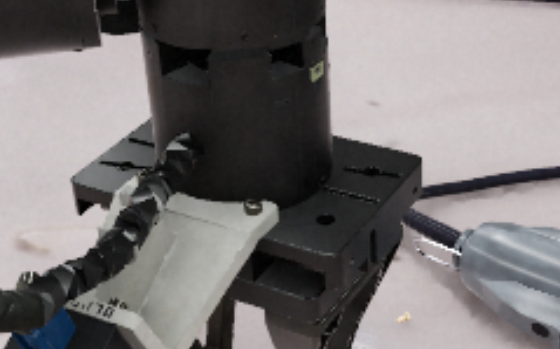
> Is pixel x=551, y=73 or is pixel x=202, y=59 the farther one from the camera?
pixel x=551, y=73
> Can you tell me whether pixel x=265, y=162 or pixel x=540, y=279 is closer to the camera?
pixel x=265, y=162
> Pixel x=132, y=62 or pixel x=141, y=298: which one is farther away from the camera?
pixel x=132, y=62
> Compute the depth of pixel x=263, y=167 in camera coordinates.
36.6cm
